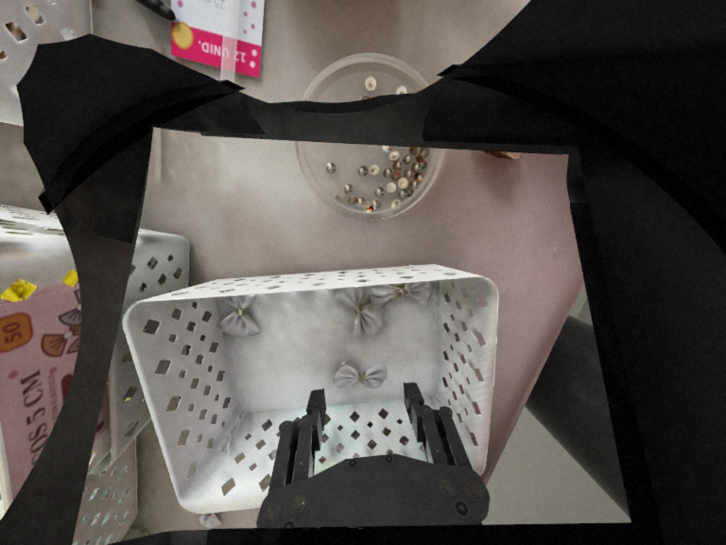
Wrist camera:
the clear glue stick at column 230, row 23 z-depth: 13.1 cm
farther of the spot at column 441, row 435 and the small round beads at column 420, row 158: the small round beads at column 420, row 158
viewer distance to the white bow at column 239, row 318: 17.1 cm
